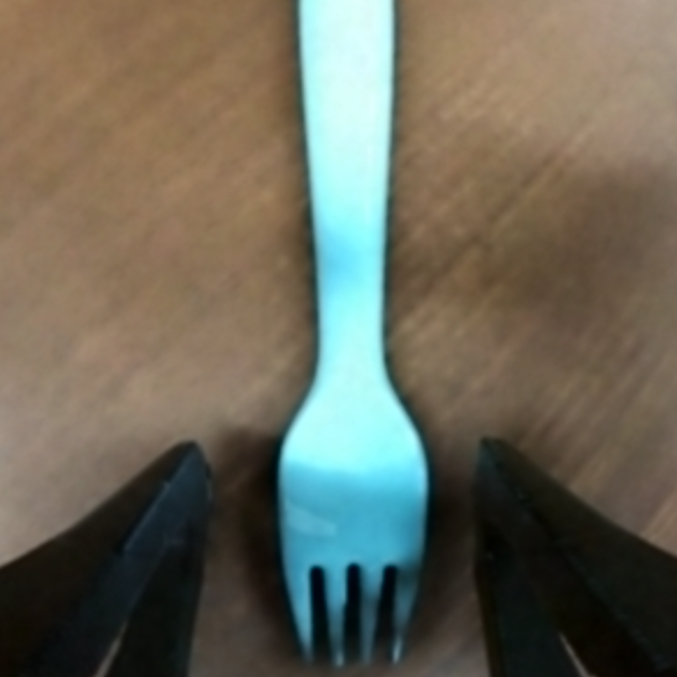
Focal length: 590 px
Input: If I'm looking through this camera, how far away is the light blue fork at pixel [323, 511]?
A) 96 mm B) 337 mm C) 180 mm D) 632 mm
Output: A) 96 mm
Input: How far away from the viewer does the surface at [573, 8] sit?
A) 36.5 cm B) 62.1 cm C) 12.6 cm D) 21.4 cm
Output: C) 12.6 cm
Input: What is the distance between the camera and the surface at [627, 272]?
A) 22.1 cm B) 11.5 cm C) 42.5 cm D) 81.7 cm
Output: B) 11.5 cm
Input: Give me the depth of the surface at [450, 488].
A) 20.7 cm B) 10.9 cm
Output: B) 10.9 cm
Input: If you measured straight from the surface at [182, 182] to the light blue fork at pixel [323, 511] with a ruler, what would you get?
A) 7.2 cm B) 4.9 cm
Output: A) 7.2 cm
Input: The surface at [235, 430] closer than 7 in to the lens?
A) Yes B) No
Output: A) Yes
